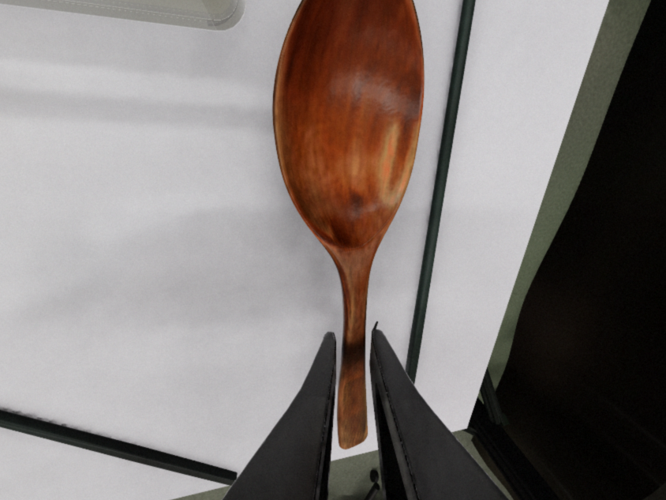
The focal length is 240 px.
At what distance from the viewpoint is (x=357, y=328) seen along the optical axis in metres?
0.092

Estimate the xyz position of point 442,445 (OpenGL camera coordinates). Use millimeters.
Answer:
(24, -41, -49)

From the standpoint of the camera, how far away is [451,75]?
0.101 meters

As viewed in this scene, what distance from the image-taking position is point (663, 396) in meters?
0.692

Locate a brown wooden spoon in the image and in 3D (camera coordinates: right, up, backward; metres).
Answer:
(319, 92), at (-0.003, 0.041, -0.065)

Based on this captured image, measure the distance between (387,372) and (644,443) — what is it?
4.478ft

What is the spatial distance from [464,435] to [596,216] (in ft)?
4.564

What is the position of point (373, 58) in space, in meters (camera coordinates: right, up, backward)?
(0.011, 0.049, -0.063)

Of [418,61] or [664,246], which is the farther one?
[664,246]

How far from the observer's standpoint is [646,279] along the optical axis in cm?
72.3

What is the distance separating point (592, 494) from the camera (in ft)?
2.968

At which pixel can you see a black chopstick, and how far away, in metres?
(203, 469), 0.152 metres

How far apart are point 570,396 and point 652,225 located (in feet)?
2.382

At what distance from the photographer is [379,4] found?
0.055m

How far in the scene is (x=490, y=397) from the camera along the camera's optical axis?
93.7 cm

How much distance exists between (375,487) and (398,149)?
182.8cm

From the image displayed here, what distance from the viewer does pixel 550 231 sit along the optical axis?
94.9 centimetres

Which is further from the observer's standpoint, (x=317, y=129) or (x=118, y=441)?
(x=118, y=441)

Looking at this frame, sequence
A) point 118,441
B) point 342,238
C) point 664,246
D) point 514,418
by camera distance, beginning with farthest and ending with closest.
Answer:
1. point 514,418
2. point 664,246
3. point 118,441
4. point 342,238
